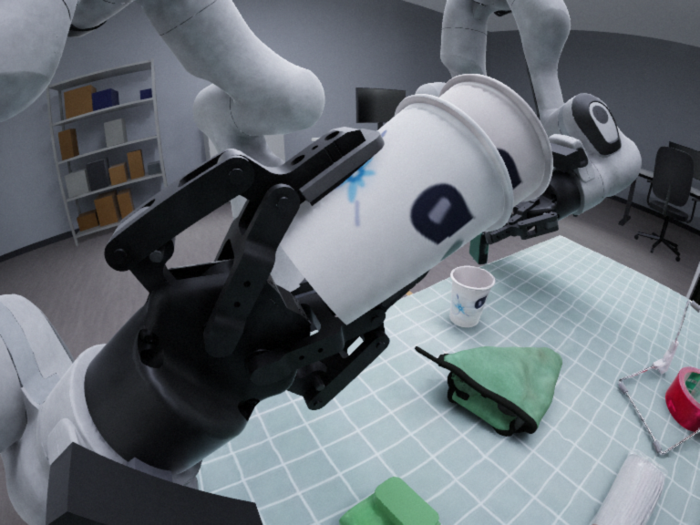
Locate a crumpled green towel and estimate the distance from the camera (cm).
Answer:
[496,394], 31.8 cm

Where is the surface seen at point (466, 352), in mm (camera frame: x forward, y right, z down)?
(364, 143, 111)

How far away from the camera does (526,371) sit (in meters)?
0.340

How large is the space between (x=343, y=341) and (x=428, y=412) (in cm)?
27.9

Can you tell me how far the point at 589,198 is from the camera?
0.382 m

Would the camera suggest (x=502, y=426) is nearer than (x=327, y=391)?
No

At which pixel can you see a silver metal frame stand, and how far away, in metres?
(667, 356), 0.315 metres

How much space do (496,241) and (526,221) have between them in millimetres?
52

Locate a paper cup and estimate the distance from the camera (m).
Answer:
(398,220), 0.107 m

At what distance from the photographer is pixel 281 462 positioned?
11.58 inches

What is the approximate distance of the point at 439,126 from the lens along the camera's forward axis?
0.108 meters

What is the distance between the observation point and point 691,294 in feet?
2.048

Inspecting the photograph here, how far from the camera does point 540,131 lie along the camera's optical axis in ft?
0.355

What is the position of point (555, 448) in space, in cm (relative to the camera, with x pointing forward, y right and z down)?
(27.9, 24.6, 22.3)

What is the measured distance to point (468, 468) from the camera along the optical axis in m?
0.280

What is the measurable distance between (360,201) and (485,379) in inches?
12.53

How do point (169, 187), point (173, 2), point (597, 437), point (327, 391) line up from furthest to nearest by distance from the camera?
1. point (597, 437)
2. point (173, 2)
3. point (327, 391)
4. point (169, 187)

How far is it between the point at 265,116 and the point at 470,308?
1.394 ft

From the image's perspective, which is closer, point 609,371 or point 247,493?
point 247,493

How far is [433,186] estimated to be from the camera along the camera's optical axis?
4.17 inches
